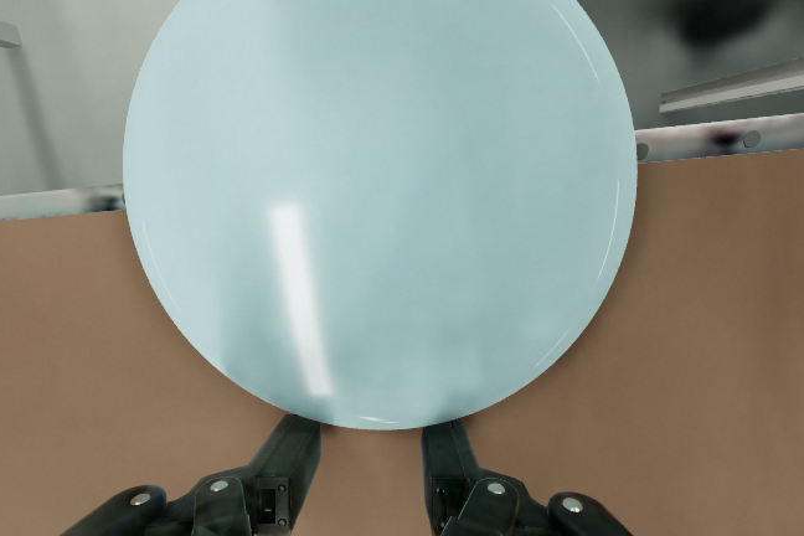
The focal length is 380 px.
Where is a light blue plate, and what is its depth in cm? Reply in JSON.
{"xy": [295, 150], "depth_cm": 11.7}
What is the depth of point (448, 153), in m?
0.116
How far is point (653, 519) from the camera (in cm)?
18.1
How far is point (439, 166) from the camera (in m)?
0.117
